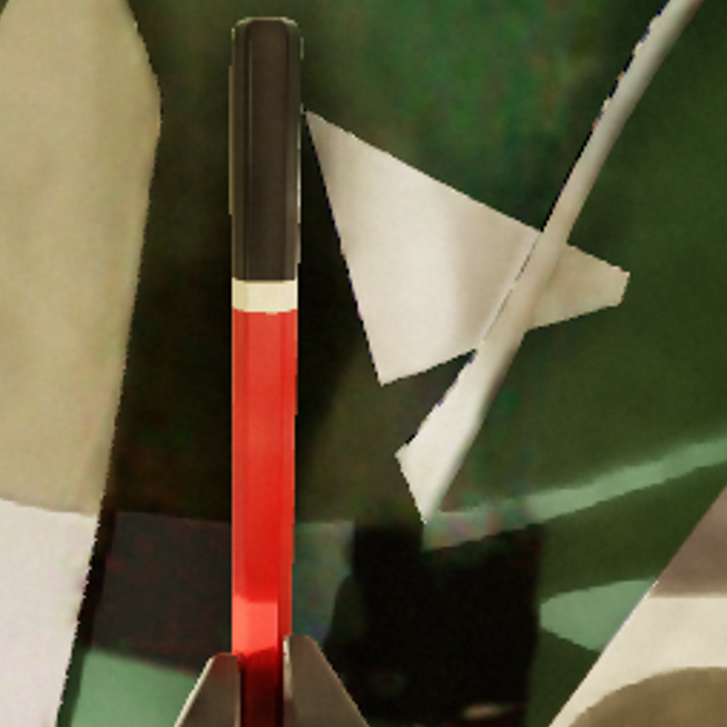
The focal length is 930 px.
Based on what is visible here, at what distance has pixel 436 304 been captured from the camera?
11.5 cm

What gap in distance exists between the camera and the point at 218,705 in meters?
0.09

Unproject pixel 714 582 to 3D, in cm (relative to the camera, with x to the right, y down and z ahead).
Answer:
(11.9, 7.6, 32.8)

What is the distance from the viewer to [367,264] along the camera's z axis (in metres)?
0.11

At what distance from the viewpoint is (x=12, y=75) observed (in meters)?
0.10

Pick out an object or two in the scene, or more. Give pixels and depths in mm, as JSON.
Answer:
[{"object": "red pencil", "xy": [256, 150], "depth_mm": 92}, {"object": "white paper scrap", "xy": [436, 261], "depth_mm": 114}]

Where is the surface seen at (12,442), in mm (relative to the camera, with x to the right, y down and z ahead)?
(-44, 10, 113)

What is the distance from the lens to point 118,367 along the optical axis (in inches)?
4.42

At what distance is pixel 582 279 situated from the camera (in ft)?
0.38

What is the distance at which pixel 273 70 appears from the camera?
0.09 m

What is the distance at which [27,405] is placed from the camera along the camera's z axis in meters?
0.11

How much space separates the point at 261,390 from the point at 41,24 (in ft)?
0.15
